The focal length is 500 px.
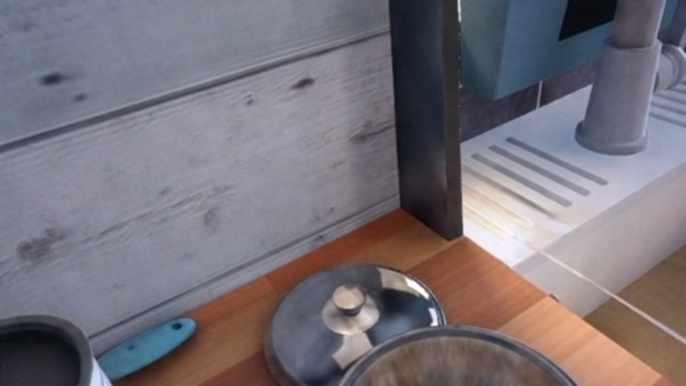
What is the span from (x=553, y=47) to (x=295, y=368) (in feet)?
0.885

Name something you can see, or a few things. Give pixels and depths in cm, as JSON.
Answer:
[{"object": "slotted metal spatula", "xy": [142, 355], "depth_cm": 23.4}]

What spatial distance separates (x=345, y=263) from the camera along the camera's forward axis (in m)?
0.289

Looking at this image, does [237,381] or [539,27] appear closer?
[237,381]

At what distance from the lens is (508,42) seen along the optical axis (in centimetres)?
31.0

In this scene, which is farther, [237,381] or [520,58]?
[520,58]

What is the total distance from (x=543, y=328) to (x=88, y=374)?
19.4 cm

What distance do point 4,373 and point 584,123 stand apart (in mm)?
369

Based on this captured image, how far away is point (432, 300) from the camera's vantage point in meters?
0.253

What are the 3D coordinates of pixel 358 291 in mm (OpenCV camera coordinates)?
(7, 47, 237)

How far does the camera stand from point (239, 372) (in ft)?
0.771

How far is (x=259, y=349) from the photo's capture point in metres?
0.245

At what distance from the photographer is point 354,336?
0.228m

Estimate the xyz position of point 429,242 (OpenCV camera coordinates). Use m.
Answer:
(0.052, 0.030, 0.296)

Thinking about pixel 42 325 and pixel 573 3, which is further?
pixel 573 3

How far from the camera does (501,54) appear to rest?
31.3 centimetres

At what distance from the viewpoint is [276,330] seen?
0.799ft

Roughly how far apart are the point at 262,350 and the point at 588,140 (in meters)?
0.270
